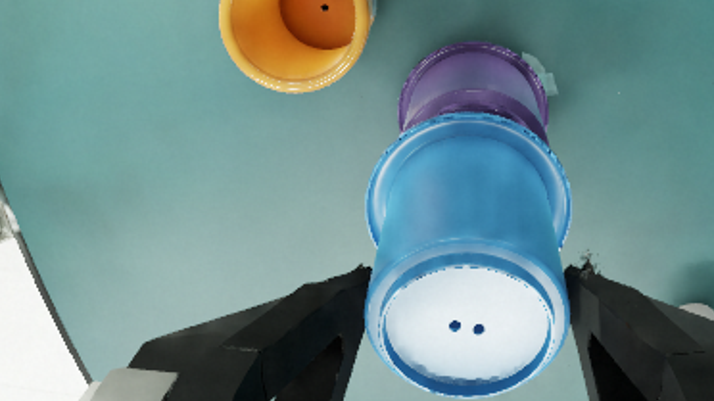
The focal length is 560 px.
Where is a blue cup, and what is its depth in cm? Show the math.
Position in the image: (469, 275)
Endpoints: (376, 255), (559, 255)
Size in the image = 559 - 376 = 183 px
Actual size ~ 4.8 cm
Depth = focal length * actual size / size in the image = 560 * 4.8 / 183 = 14.7 cm
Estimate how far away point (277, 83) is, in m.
0.21
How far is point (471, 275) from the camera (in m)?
0.14
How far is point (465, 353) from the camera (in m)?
0.15
